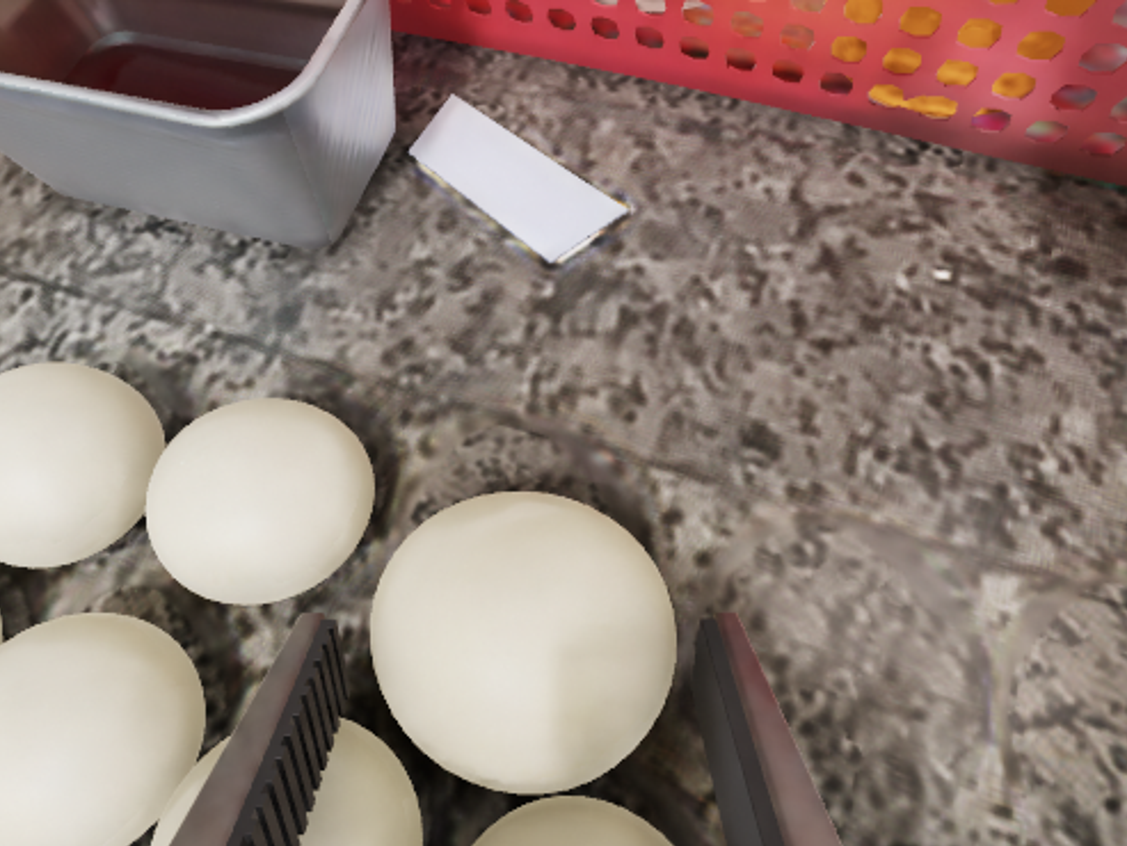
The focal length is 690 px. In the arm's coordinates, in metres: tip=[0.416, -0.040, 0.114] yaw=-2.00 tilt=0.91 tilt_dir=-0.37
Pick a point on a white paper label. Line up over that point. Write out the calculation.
White paper label: pixel (497, 156)
Where the gripper would land: (530, 628)
Gap right in the image: about -0.013 m
Gap up in the image: about 0.154 m
Image right, in the arm's axes = (cos(yaw), sin(yaw)) = (cos(-2.00), sin(-2.00)) = (-0.416, -0.909)
Image up, in the arm's axes = (-sin(yaw), cos(yaw)) = (0.909, -0.416)
Move = gap right * image right + gap up * image up = -0.013 * (-0.416, -0.909) + 0.154 * (0.909, -0.416) = (0.145, -0.052) m
Target = tip + move = (0.416, -0.040) + (0.145, -0.052) = (0.561, -0.092) m
Length of the move = sqrt(0.145^2 + (-0.052)^2) = 0.154 m
Lined up before the move (within 0.02 m)? 0.154 >= 0.02, so no
